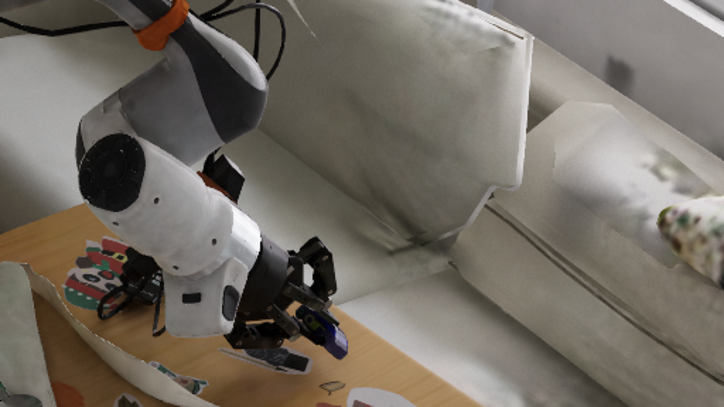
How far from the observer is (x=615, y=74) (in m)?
3.653

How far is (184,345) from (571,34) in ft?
6.254

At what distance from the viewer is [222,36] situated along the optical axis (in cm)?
178.9

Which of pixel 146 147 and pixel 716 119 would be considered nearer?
pixel 146 147

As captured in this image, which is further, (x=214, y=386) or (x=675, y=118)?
(x=675, y=118)

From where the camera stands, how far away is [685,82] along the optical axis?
139.68 inches

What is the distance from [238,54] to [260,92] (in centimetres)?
4.0

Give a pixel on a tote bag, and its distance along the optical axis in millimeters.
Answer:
[17,363], 1838 millimeters

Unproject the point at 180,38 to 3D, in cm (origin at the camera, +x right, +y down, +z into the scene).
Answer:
(-16.0, -14.5, 174.5)

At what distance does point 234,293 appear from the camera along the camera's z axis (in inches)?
70.57

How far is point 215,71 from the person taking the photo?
1.750m

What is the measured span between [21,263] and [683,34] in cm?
186.8

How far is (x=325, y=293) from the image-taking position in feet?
6.318

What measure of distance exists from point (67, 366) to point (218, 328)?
0.178 metres

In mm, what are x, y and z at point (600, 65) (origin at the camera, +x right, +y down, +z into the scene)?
(442, -256, 3674)

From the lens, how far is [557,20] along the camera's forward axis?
3.724 metres

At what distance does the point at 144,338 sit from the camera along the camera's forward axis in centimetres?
193.8

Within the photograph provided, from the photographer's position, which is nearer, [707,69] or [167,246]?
[167,246]
